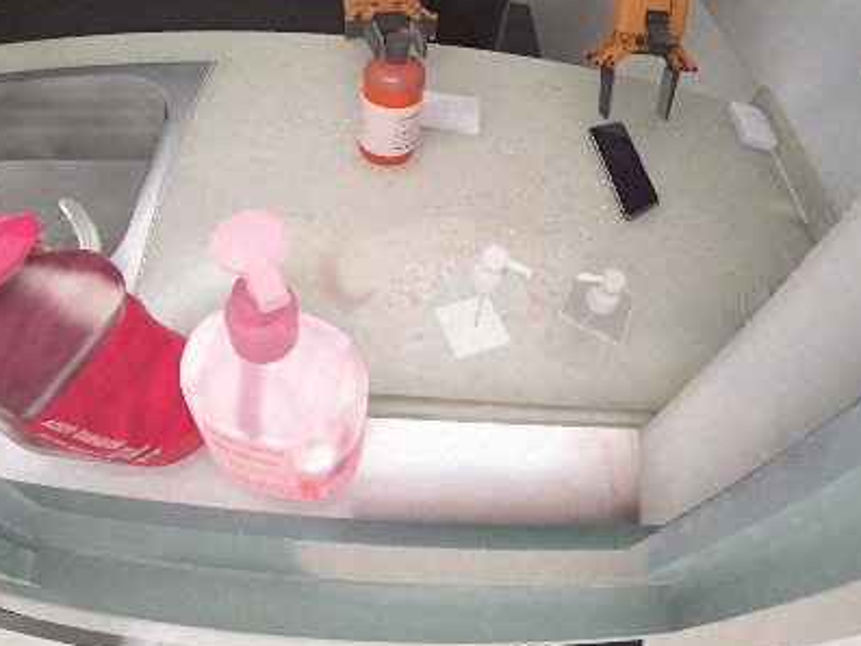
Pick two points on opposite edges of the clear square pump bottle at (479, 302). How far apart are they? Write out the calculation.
Physical size ≈ 9.1 cm
Opposite edges: (466, 258), (494, 348)
Size in pixels = √((494 − 466)² + (348 − 258)²) = 94 px
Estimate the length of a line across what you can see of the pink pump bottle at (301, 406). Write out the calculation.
Physical size ≈ 10.1 cm
Opposite edges: (189, 403), (366, 408)
Size in pixels = √((366 − 189)² + (408 − 403)²) = 177 px
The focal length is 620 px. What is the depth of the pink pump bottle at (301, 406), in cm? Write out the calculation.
Distance = focal length × physical size ÷ size in pixels = 620 × 10.1 ÷ 177 = 35.4 cm
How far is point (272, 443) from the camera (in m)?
0.338
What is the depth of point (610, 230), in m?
0.702
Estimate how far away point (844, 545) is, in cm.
23.3
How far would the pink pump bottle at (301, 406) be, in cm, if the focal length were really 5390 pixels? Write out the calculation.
Distance = focal length × physical size ÷ size in pixels = 5390 × 10.1 ÷ 177 = 307.6 cm
